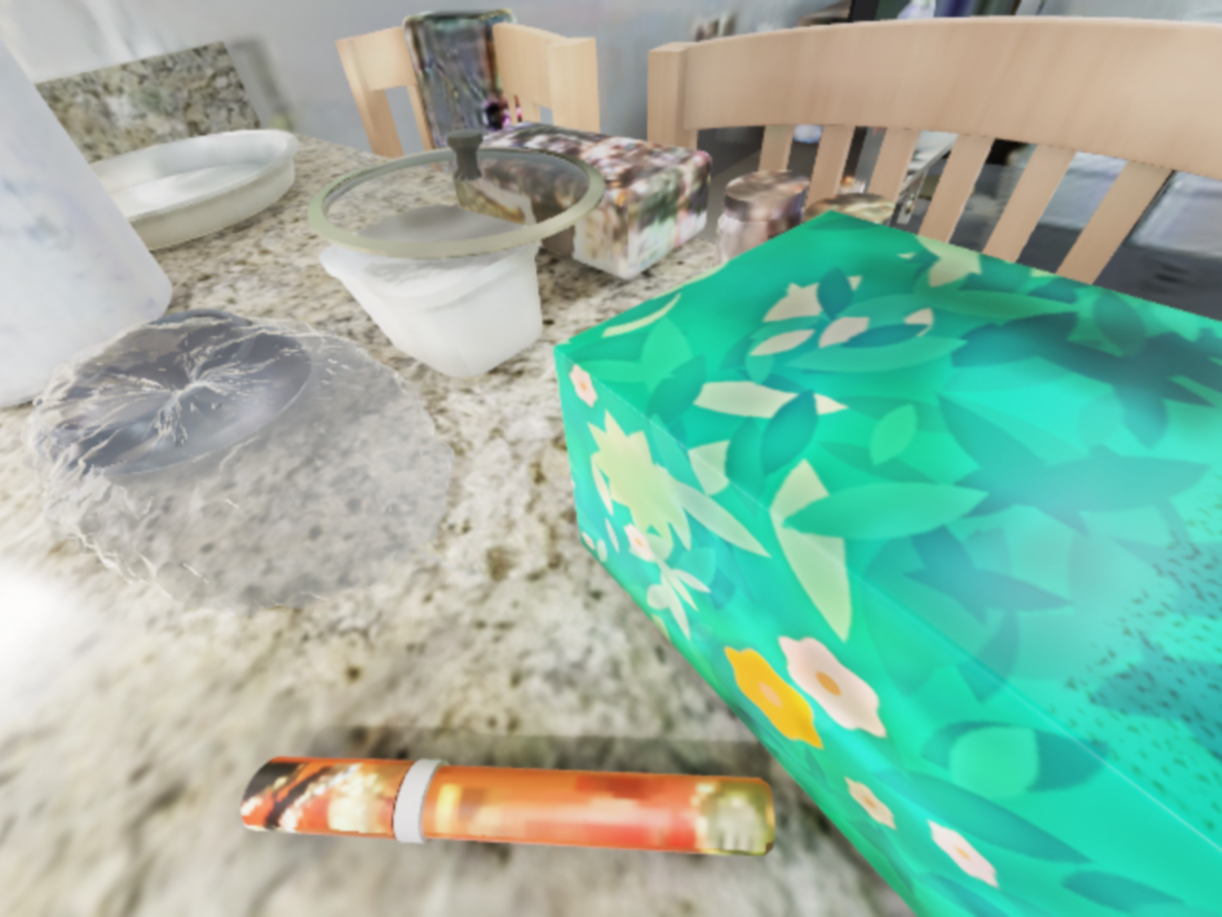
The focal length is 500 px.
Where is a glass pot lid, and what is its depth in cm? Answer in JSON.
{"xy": [442, 209], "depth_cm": 24.9}
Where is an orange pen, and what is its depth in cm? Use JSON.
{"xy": [434, 789], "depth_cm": 13.2}
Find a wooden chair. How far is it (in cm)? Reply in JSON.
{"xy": [1089, 81], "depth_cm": 30.6}
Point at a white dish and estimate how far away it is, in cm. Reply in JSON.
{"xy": [256, 174], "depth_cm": 48.4}
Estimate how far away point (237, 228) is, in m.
0.494
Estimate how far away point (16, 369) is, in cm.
30.1
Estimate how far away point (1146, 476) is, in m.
0.087
